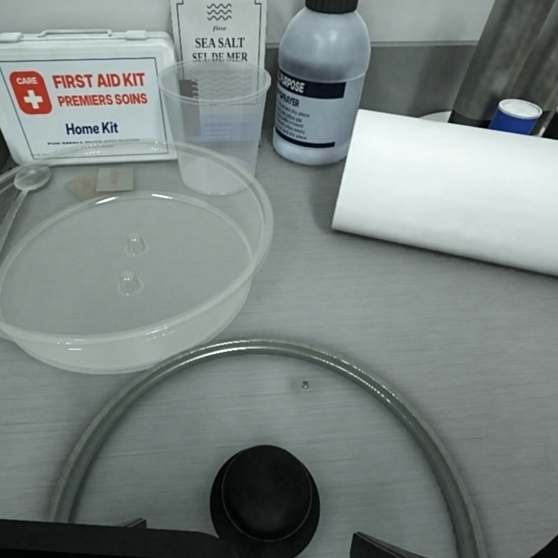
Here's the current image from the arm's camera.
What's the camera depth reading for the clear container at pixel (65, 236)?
38.8 cm
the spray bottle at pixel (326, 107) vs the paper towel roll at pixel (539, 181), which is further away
the spray bottle
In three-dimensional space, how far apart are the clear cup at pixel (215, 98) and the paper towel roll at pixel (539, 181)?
33.8 cm
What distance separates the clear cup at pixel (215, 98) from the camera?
47.4 cm
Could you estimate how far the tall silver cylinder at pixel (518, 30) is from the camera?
42.1 cm
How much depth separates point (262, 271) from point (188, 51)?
6.6 cm
